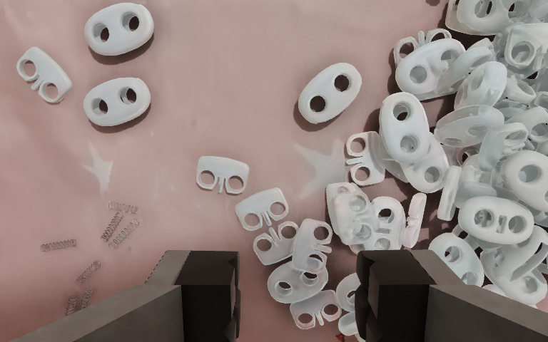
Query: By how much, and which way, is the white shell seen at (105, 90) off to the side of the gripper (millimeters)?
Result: Left 58 mm.
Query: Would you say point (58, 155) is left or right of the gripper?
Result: Left.
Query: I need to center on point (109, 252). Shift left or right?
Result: Left.
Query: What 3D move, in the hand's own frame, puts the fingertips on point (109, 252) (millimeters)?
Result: Left 65 mm, down 19 mm, forward 56 mm.
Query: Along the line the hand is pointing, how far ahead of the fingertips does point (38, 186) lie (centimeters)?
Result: 5.8 cm.
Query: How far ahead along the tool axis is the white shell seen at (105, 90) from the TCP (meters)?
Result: 0.049 m.
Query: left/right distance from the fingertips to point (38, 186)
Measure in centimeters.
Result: Left 8.9 cm.
